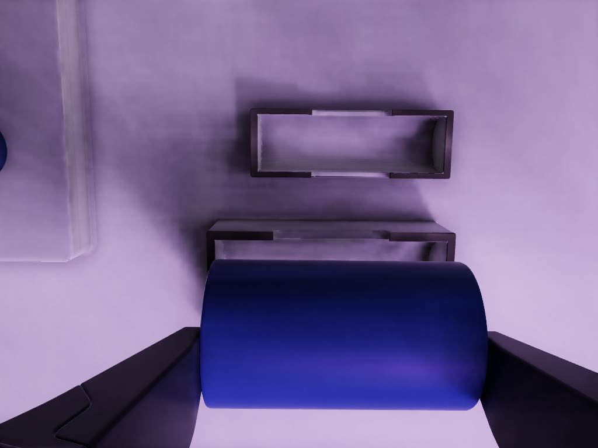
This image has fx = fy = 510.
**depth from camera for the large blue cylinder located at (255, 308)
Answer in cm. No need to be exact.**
about 10 centimeters

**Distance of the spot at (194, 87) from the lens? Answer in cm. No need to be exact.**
about 15 centimeters

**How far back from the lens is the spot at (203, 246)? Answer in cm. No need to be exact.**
about 16 centimeters

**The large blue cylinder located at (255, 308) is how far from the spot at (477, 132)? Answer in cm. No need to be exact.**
about 9 centimeters

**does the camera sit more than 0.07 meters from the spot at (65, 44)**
yes

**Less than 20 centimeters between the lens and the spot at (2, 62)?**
yes

